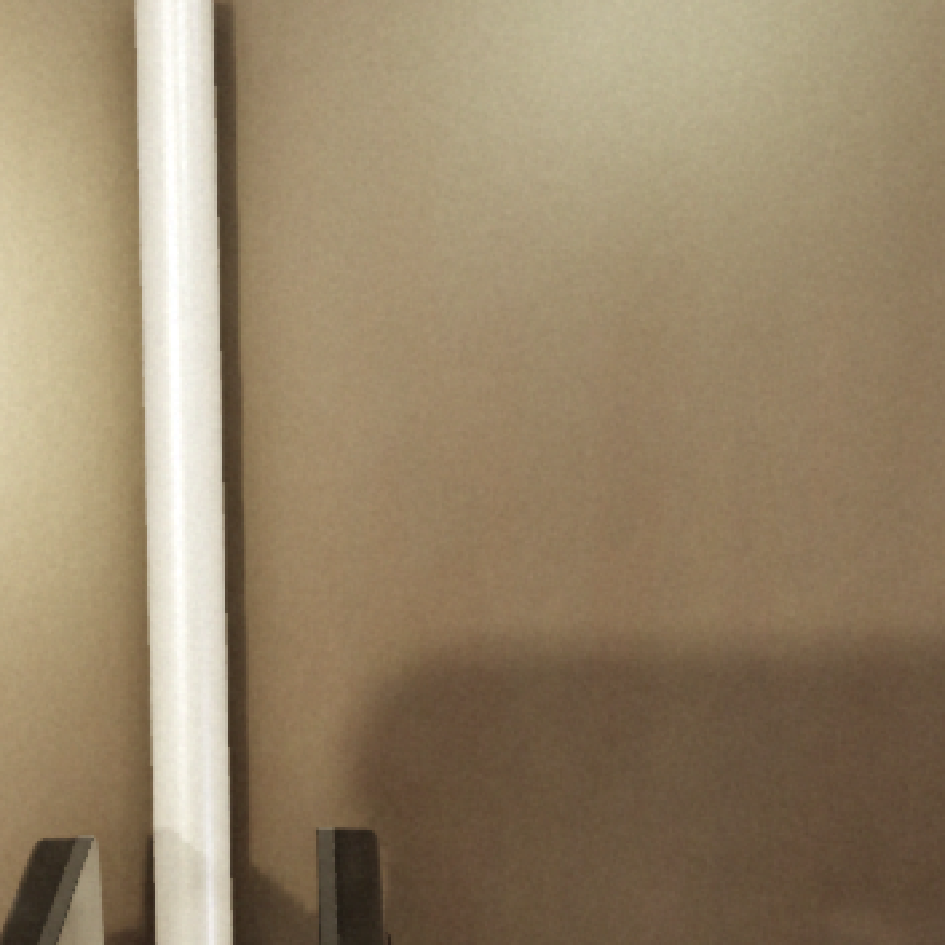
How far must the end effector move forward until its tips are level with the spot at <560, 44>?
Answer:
Still 4.3 cm.
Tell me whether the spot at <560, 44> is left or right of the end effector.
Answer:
It's right for the spot at <560, 44>.
